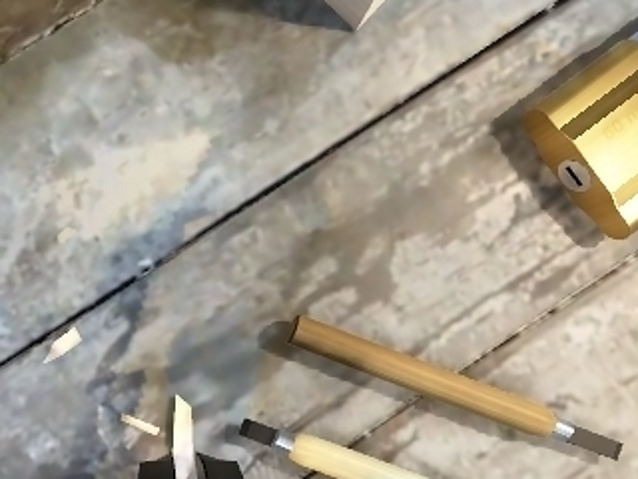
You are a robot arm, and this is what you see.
Is the wooden handled chisel seen at (463,394) more than 11 cm from where the picture was taken? Return a boolean.
True
How far into the scene is the brass padlock seen at (617,166), counting from the camera?
26.8 cm
What depth does the camera see the spot at pixel (487,400) at?
24.3 cm
Checking: how far is the spot at pixel (579,96) from my camera right now?
27.3 cm
